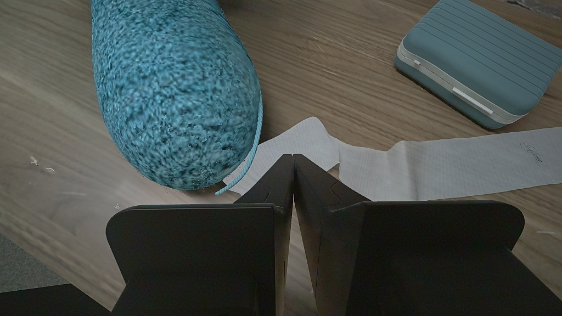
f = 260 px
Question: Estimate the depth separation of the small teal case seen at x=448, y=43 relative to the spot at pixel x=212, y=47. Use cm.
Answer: 6.4 cm more distance.

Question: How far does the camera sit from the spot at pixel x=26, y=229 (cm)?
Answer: The camera is 20.3 cm from the spot at pixel x=26, y=229.

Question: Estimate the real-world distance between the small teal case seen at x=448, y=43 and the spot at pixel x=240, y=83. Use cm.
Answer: approx 18.3 cm

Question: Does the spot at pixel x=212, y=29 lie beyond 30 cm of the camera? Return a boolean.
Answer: false

